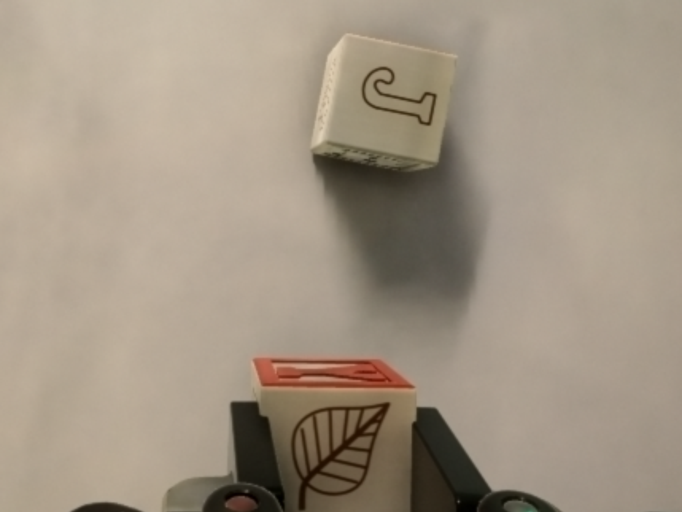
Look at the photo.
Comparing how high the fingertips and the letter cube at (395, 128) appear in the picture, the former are lower.
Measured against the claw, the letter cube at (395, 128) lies right.
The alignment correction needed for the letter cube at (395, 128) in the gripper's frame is 2.5 centimeters right and 6.2 centimeters up.
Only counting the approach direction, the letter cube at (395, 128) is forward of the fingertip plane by 5.5 centimeters.
